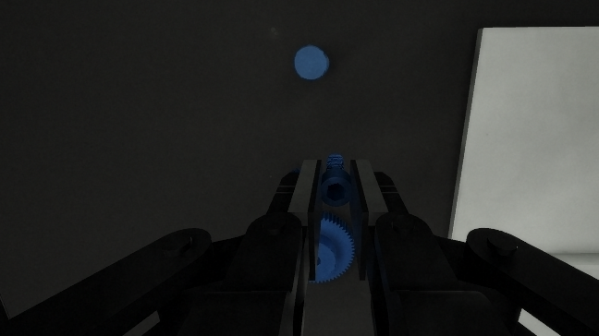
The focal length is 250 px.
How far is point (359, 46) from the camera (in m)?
0.164
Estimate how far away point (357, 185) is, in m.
0.077
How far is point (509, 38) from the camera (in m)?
0.156
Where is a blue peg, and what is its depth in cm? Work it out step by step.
Pixel: (313, 64)
Opposite edges: (298, 50), (322, 75)
Size in the image = sqrt((322 - 298)**2 + (75 - 50)**2) = 35 px
Real size ~ 1.6 cm
Depth = focal length * real size / size in the image = 250 * 1.6 / 35 = 11.4 cm
